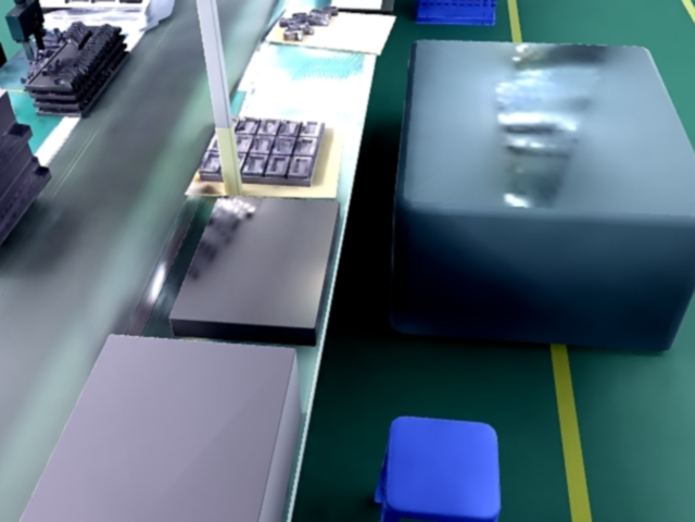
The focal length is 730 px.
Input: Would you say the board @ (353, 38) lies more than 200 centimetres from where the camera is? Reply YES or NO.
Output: YES
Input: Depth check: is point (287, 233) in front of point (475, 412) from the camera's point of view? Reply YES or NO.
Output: YES
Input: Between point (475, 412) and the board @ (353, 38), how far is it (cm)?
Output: roughly 152 centimetres
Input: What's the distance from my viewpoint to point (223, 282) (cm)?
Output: roughly 177 centimetres
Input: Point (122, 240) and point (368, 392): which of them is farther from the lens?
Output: point (368, 392)
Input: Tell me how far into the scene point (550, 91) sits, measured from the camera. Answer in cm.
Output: roughly 290 centimetres
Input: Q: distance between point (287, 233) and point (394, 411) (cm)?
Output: roughly 90 centimetres
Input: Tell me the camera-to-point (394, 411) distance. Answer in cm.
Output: roughly 251 centimetres
